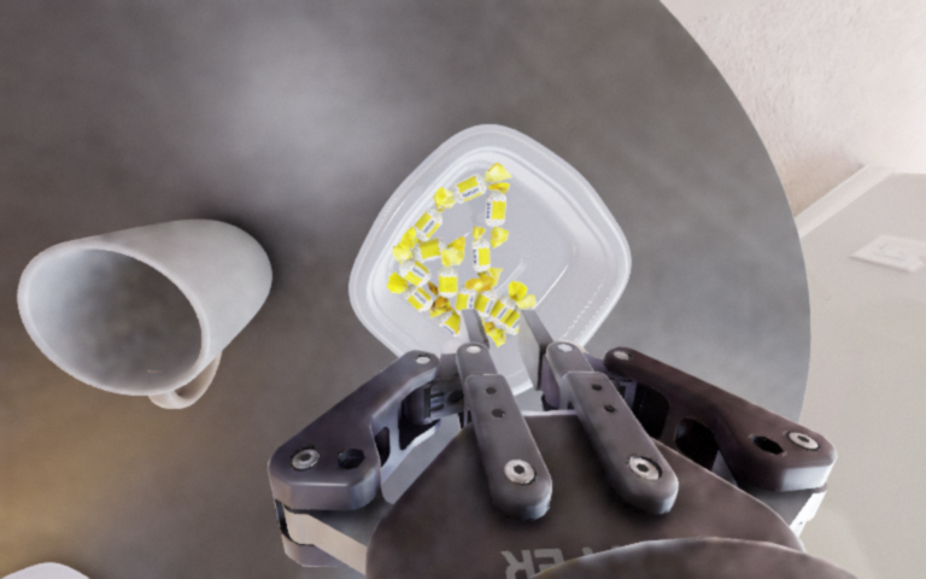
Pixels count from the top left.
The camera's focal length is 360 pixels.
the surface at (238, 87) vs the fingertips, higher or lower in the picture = higher
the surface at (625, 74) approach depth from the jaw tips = 127mm
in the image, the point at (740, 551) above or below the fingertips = below
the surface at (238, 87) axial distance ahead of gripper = 129mm
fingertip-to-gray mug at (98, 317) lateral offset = 233mm left
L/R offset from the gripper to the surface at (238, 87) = 159mm left
